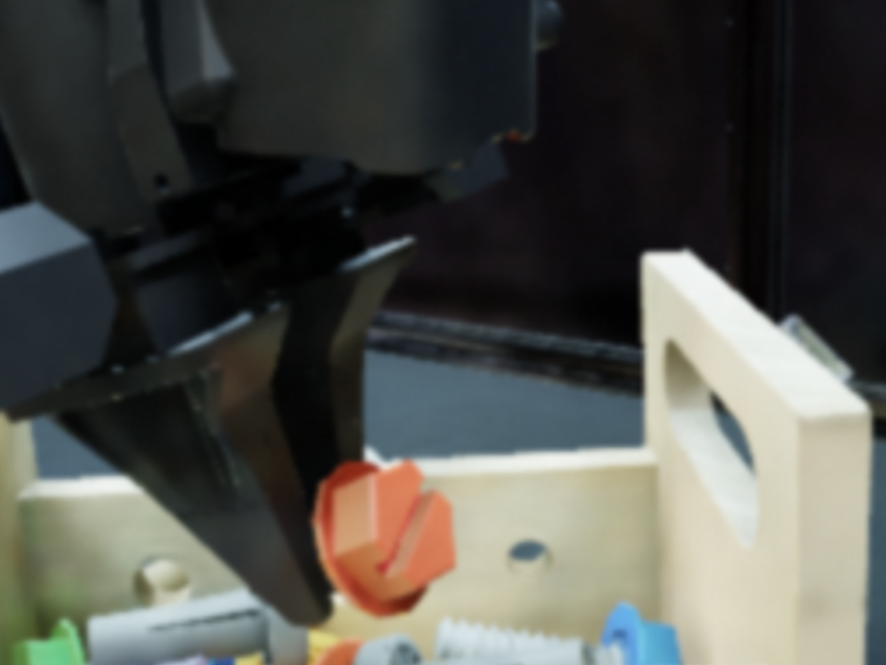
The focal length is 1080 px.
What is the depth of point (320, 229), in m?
0.251
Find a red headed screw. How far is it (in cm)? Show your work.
Position in the image: (397, 554)
Opposite edges: (375, 462), (392, 615)
Size in the image = √((392 - 375)² + (615 - 462)²) = 154 px
Actual size ≈ 3.3 cm
Depth = focal length · actual size / size in the image = 1080 · 3.3 / 154 = 23.1 cm
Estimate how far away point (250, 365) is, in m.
0.203
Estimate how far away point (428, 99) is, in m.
0.170
